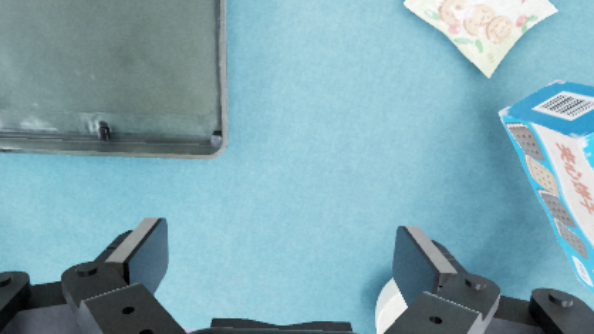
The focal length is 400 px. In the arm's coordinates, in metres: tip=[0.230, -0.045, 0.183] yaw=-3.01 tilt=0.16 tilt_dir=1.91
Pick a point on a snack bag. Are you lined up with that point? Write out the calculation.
Snack bag: at (466, 6)
Spot straight below the gripper: (275, 88)
Error right in the image ~ 0.169 m
Error up in the image ~ 0.085 m
Image right, in the arm's axes = (cos(yaw), sin(yaw)) = (cos(-3.01), sin(-3.01)) = (-0.991, -0.131)
Image up, in the arm's axes = (-sin(yaw), cos(yaw)) = (0.131, -0.991)
Move = error right * image right + error up * image up = 0.169 * (-0.991, -0.131) + 0.085 * (0.131, -0.991) = (-0.156, -0.106) m
New position = tip + move = (0.230, -0.045) + (-0.156, -0.106) = (0.074, -0.151) m
Length of the move = sqrt((-0.156)**2 + (-0.106)**2) = 0.189 m
Lined up (within 0.02 m)? 0.189 >= 0.02, so no
